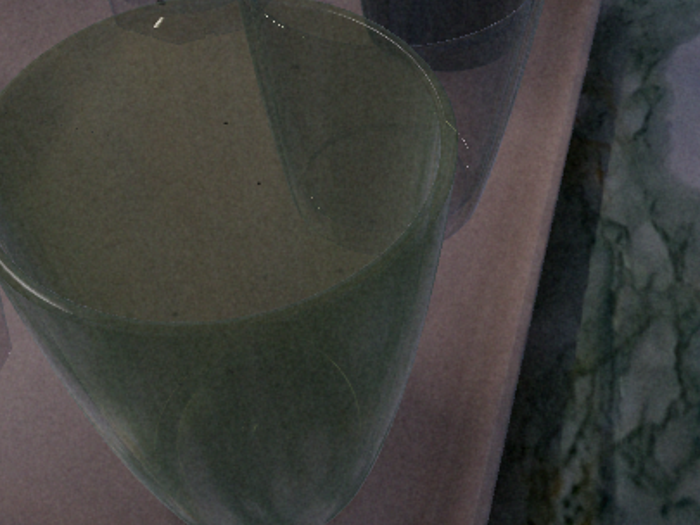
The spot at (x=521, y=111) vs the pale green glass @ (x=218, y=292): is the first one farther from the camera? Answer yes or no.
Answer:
Yes
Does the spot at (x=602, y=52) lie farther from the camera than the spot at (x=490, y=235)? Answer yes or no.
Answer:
Yes
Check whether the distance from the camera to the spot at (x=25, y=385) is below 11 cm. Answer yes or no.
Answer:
No
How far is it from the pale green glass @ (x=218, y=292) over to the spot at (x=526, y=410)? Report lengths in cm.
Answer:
Estimated: 7.9 cm.
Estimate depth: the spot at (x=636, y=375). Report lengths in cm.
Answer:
Depth: 22.8 cm.
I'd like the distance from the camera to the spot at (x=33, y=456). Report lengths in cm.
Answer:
21.2 cm from the camera.
